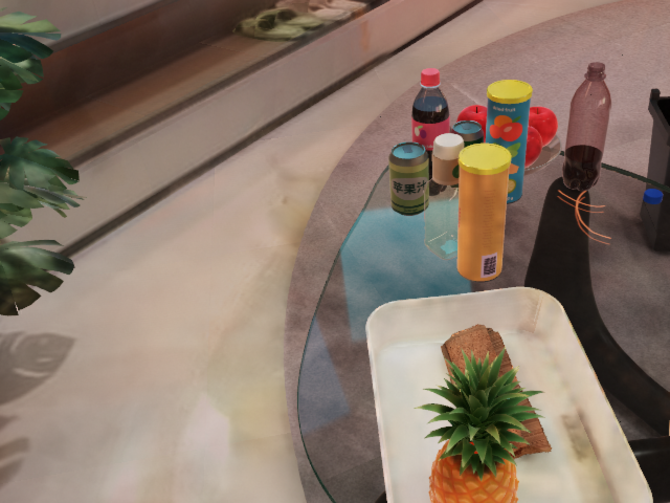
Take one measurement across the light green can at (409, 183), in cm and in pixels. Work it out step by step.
Physical span ~ 12.6 cm
Opposite edges: (407, 141), (411, 215)
Apparent span = sqrt((411 - 407)**2 + (215 - 141)**2) = 74 px
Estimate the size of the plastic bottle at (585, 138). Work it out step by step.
Physical span ~ 21.4 cm
Opposite edges: (577, 188), (598, 62)
Apparent span = sqrt((598 - 577)**2 + (188 - 62)**2) = 128 px
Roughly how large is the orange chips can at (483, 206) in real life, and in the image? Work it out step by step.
Physical span ~ 21.1 cm
Opposite edges: (482, 282), (484, 143)
Apparent span = sqrt((484 - 482)**2 + (282 - 143)**2) = 139 px
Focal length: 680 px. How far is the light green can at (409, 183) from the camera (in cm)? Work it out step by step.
Depth = focal length * physical span / apparent span = 680 * 12.6 / 74 = 115.8 cm
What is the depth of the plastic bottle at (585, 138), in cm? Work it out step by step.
Depth = focal length * physical span / apparent span = 680 * 21.4 / 128 = 113.7 cm
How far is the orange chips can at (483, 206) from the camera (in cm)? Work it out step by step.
Depth = focal length * physical span / apparent span = 680 * 21.1 / 139 = 103.2 cm
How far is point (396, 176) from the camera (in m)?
1.141
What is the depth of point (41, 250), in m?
0.868
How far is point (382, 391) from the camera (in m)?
0.878
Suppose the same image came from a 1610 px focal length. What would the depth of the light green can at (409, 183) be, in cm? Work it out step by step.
Depth = focal length * physical span / apparent span = 1610 * 12.6 / 74 = 274.1 cm
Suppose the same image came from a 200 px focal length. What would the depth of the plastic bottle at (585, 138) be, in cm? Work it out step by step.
Depth = focal length * physical span / apparent span = 200 * 21.4 / 128 = 33.4 cm
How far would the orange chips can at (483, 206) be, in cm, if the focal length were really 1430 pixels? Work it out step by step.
Depth = focal length * physical span / apparent span = 1430 * 21.1 / 139 = 217.1 cm
